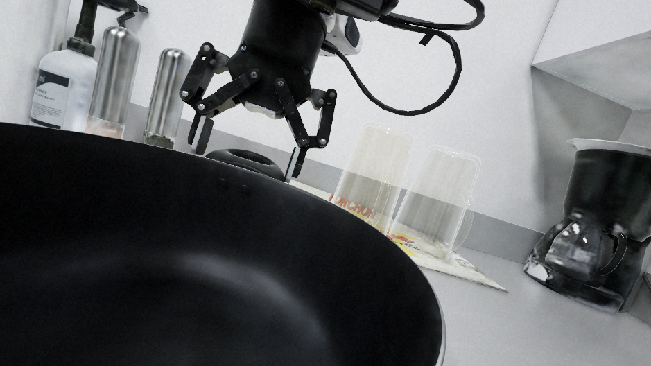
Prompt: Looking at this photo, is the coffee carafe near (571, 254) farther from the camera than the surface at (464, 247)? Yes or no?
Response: no

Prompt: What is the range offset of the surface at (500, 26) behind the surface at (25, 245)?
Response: 48.9 centimeters

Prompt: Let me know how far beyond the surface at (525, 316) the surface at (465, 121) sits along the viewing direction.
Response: 29.7 centimeters

